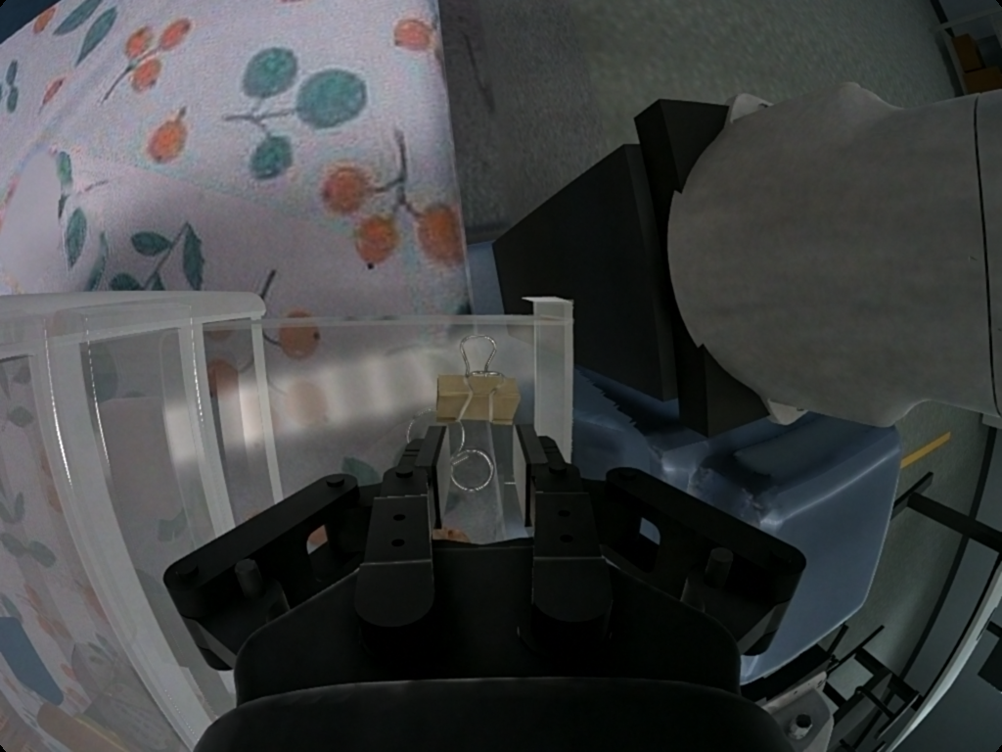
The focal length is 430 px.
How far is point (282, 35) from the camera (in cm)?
15.0
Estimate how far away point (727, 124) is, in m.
0.171
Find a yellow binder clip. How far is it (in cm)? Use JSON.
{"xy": [464, 399], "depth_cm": 17.3}
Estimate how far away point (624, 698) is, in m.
0.024
